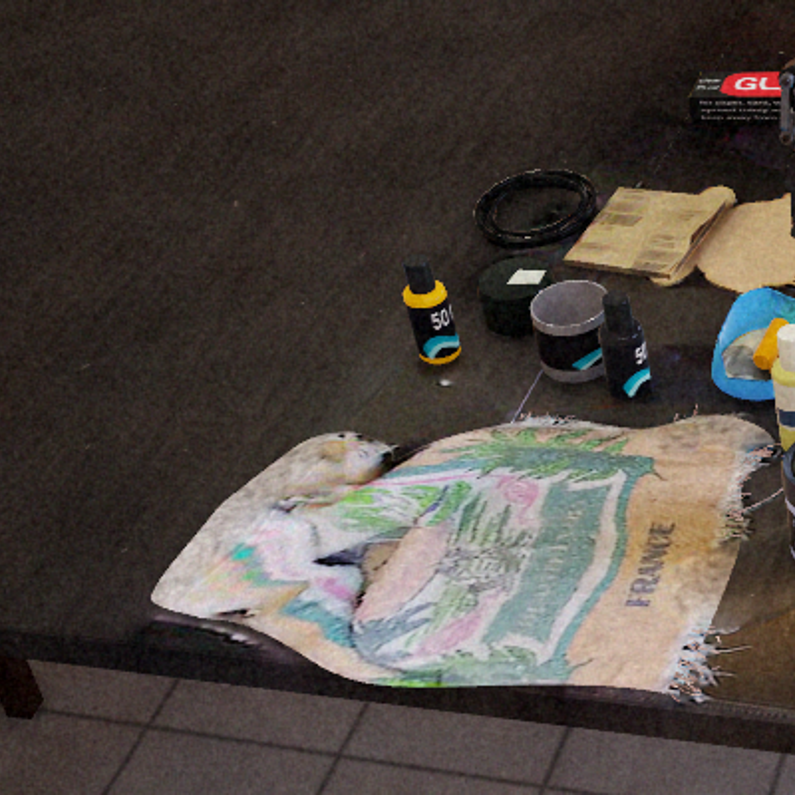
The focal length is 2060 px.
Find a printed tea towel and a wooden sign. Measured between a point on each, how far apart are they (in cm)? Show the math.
Printed tea towel: pixel (466, 531), depth ≈ 147.1 cm
Wooden sign: pixel (746, 261), depth ≈ 170.1 cm
Difference in the image plane ≈ 29.8 cm
Depth difference = 170.1 - 147.1 = 23.0 cm
Total distance = sqrt(difference in the image plane^2 + depth difference^2) = sqrt(29.8^2 + 23.0^2) = 37.6 cm
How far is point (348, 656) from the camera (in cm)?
139.1
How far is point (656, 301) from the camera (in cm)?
167.9
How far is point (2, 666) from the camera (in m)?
2.507
